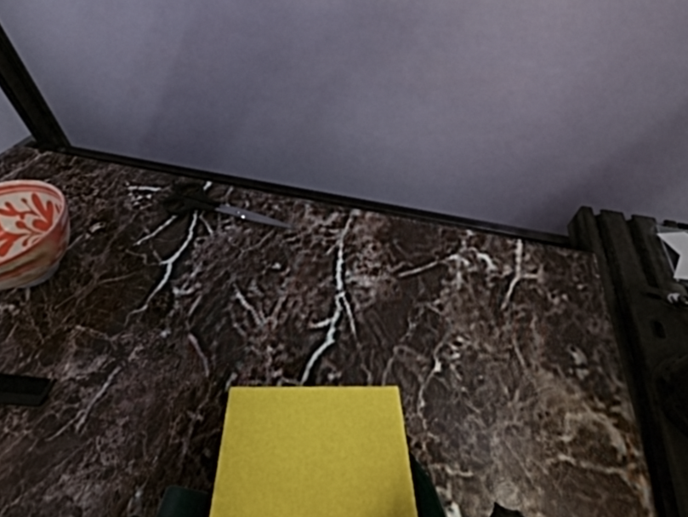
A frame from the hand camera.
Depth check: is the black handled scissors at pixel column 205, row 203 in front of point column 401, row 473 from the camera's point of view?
no
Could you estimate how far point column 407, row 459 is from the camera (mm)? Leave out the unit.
126
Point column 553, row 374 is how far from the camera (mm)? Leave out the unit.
274
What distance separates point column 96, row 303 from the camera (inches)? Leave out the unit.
11.5
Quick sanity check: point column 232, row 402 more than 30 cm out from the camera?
no
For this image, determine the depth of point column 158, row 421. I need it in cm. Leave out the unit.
23.1
